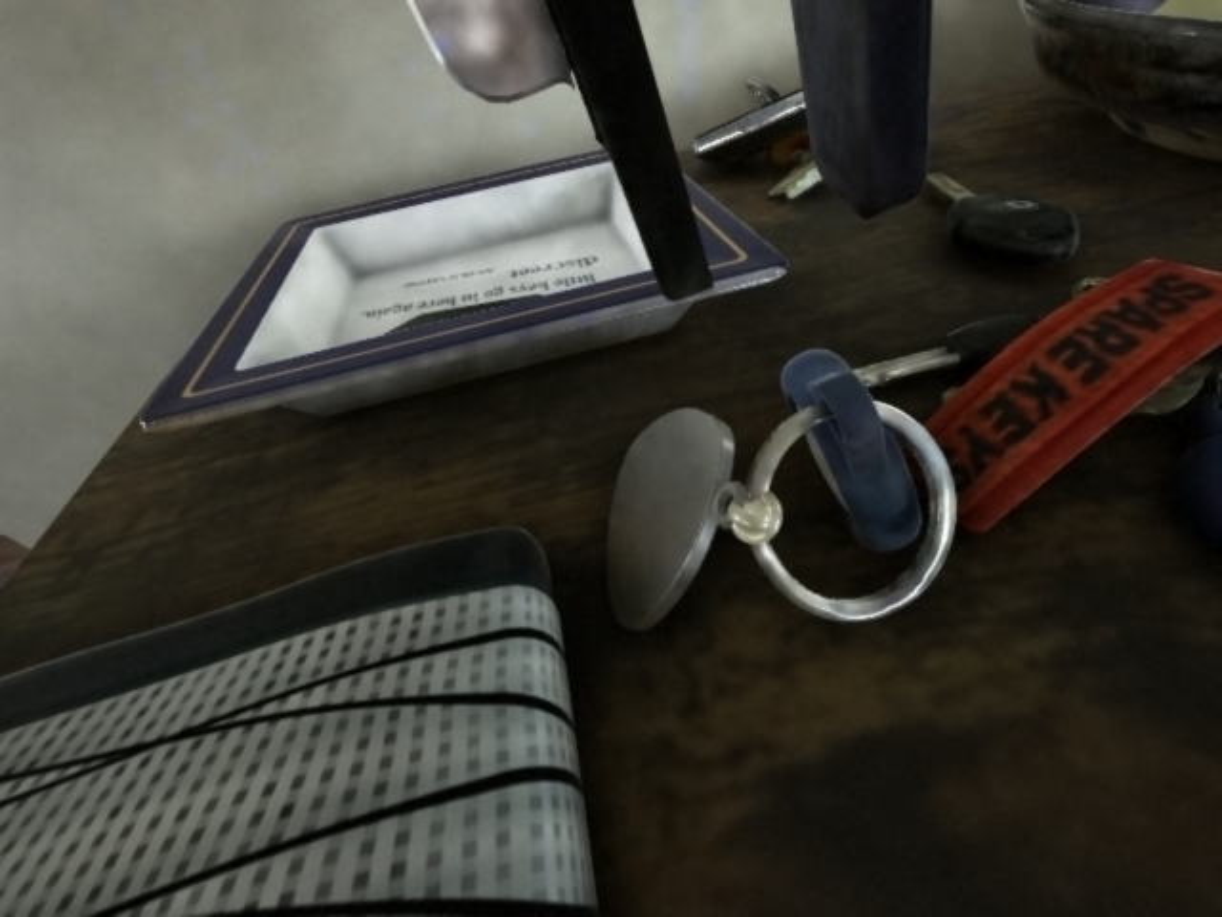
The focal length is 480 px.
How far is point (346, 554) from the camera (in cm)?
10.8
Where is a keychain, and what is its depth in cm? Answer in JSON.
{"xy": [646, 554], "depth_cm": 8.1}
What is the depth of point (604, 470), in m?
0.115
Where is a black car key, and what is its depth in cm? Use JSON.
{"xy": [1018, 235], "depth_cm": 14.1}
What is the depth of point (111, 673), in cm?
7.6
